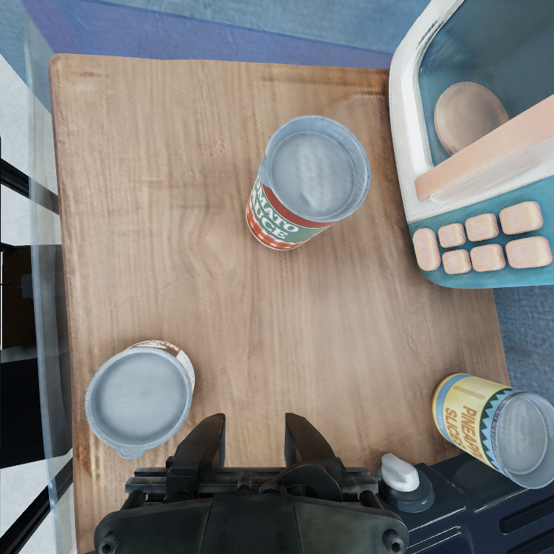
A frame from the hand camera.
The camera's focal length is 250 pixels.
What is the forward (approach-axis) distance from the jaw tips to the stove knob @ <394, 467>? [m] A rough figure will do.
0.07 m

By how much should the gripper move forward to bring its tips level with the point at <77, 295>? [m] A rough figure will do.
0.03 m

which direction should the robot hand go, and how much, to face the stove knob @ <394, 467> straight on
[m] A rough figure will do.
right by 0.11 m, down by 0.06 m

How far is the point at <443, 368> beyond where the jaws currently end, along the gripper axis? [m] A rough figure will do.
0.09 m

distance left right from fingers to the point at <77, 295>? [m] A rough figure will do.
left by 0.14 m

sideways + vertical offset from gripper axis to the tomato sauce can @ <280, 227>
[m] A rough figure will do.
right by 0.02 m, up by 0.13 m

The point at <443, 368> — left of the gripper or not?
no

